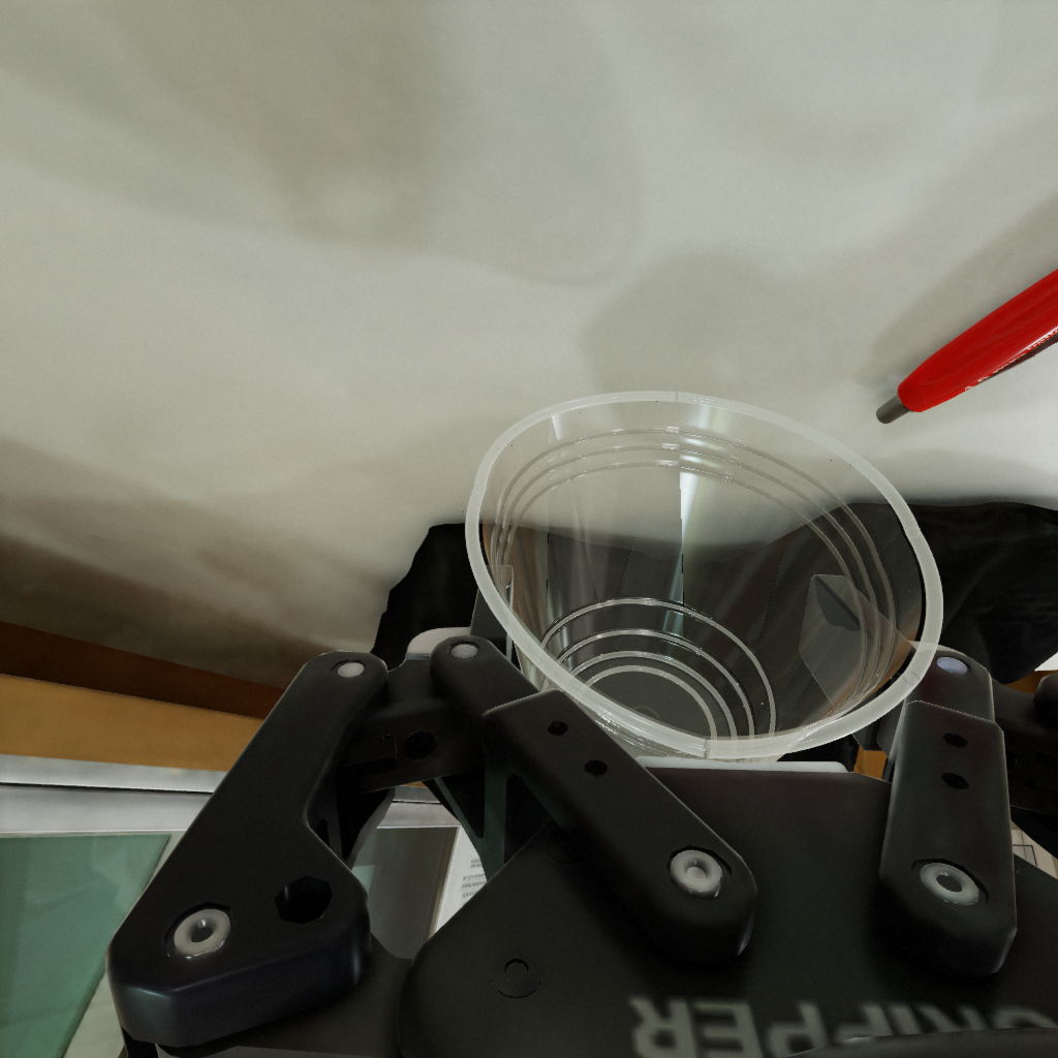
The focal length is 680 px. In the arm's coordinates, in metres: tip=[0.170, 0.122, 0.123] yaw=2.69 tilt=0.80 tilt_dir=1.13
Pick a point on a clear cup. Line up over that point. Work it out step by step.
Clear cup: pixel (726, 545)
Spot straight below the gripper: (647, 485)
Gap right in the image ~ 0.021 m
Gap up in the image ~ -0.003 m
Image right, in the arm's axes = (cos(yaw), sin(yaw)) = (cos(2.69), sin(2.69)) = (-0.900, 0.436)
Image up, in the arm's axes = (-sin(yaw), cos(yaw)) = (-0.436, -0.900)
Move = gap right * image right + gap up * image up = 0.021 * (-0.900, 0.436) + (-0.003) * (-0.436, -0.900) = (-0.018, 0.012) m
Goal = tip + move = (0.170, 0.122) + (-0.018, 0.012) = (0.152, 0.134) m
Distance to move = sqrt((-0.018)**2 + 0.012**2) = 0.022 m
Lined up to begin with (within 0.02 m)? 0.022 >= 0.02, so no
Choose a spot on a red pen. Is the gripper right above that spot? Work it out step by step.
Red pen: pixel (1021, 329)
Spot straight below the gripper: (647, 485)
Gap right in the image ~ 0.082 m
Gap up in the image ~ 0.037 m
Image right, in the arm's axes = (cos(yaw), sin(yaw)) = (cos(2.69), sin(2.69)) = (-0.900, 0.436)
Image up, in the arm's axes = (-sin(yaw), cos(yaw)) = (-0.436, -0.900)
Move = gap right * image right + gap up * image up = 0.082 * (-0.900, 0.436) + 0.037 * (-0.436, -0.900) = (-0.090, 0.002) m
Goal = tip + move = (0.170, 0.122) + (-0.090, 0.002) = (0.080, 0.124) m
Distance to move = sqrt((-0.090)**2 + 0.002**2) = 0.090 m
Lined up (within 0.02 m)? 0.090 >= 0.02, so no
